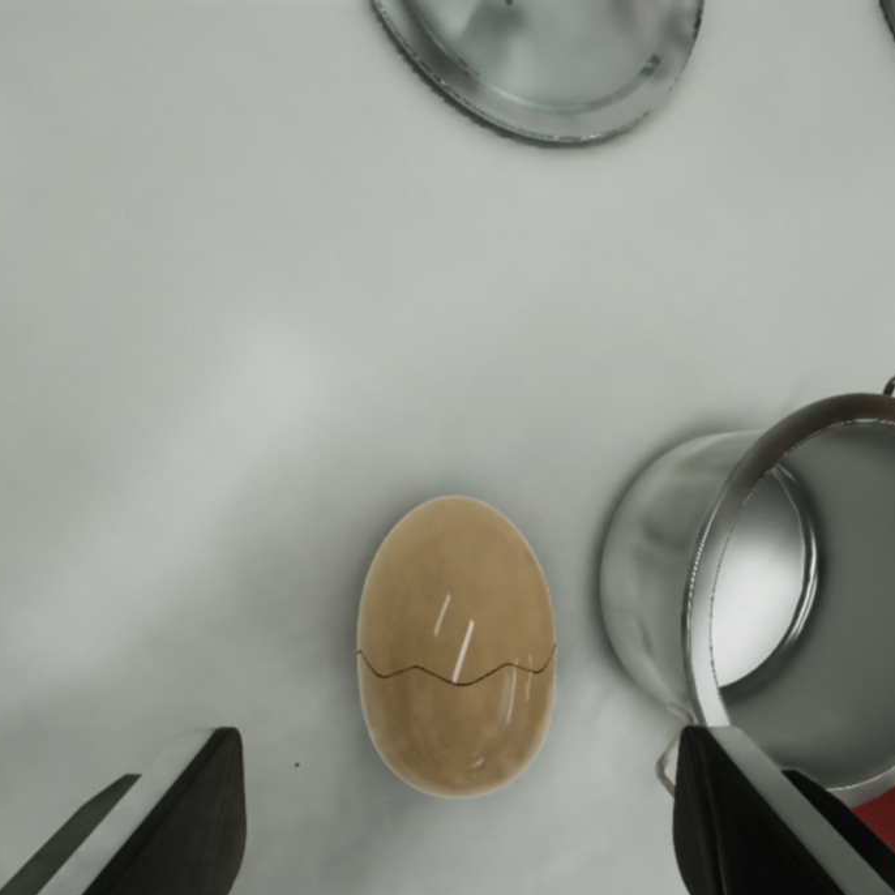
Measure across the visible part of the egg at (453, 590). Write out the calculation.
Actual size ≈ 3.9 cm
Endpoints: (363, 590), (548, 590)
Size in the image = 548 − 363 = 185 px
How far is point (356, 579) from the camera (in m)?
0.135
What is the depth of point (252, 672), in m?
0.129
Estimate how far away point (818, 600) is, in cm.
17.7
